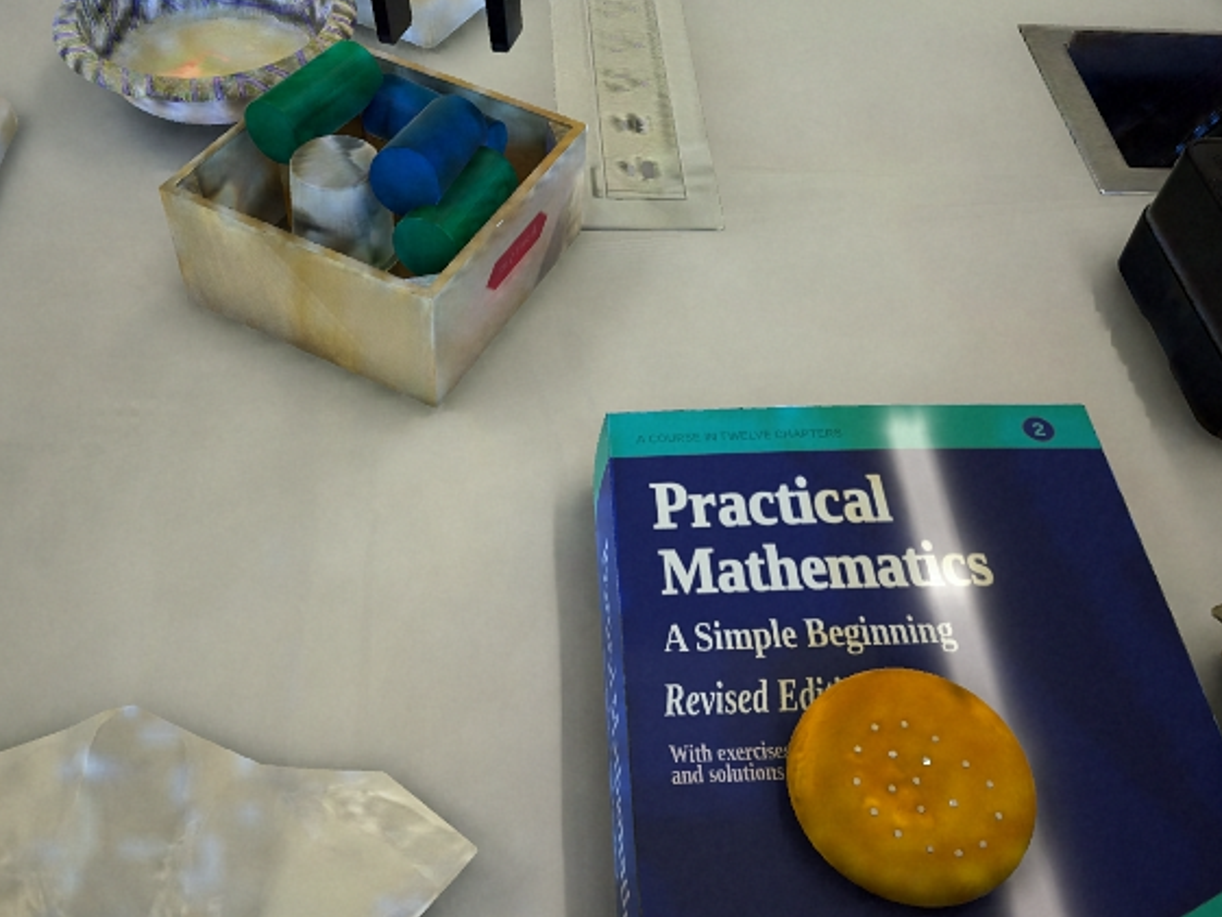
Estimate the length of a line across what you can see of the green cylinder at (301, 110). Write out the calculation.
Real size ≈ 6.5 cm
Opposite edges: (255, 143), (374, 59)
Size in the image = √((374 − 255)² + (143 − 59)²) = 146 px
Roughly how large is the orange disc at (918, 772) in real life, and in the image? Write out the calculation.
Real size ≈ 6.6 cm
Opposite edges: (862, 886), (962, 686)
Size in the image = √((962 − 862)² + (886 − 686)²) = 224 px
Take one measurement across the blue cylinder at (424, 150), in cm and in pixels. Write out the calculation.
Real size ≈ 2.8 cm
Opposite edges: (403, 129), (454, 180)
Size in the image = √((454 − 403)² + (180 − 129)²) = 72 px
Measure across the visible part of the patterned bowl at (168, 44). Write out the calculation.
Real size ≈ 14.7 cm
Opposite edges: (52, 32), (352, 32)
Size in the image = 352 − 52 = 300 px
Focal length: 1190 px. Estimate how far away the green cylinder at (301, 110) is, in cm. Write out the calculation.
Depth = focal length × real size / size in the image = 1190 × 6.5 / 146 = 53.0 cm
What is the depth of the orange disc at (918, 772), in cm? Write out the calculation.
Depth = focal length × real size / size in the image = 1190 × 6.6 / 224 = 35.1 cm
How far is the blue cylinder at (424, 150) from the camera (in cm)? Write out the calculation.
Depth = focal length × real size / size in the image = 1190 × 2.8 / 72 = 46.3 cm
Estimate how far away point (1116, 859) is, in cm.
33.5
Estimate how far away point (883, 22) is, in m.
0.711
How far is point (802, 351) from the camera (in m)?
0.529
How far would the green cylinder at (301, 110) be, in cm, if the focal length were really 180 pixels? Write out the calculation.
Depth = focal length × real size / size in the image = 180 × 6.5 / 146 = 8.0 cm
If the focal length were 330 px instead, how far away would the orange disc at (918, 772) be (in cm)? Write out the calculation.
Depth = focal length × real size / size in the image = 330 × 6.6 / 224 = 9.7 cm
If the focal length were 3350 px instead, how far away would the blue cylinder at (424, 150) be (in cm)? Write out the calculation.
Depth = focal length × real size / size in the image = 3350 × 2.8 / 72 = 130.3 cm
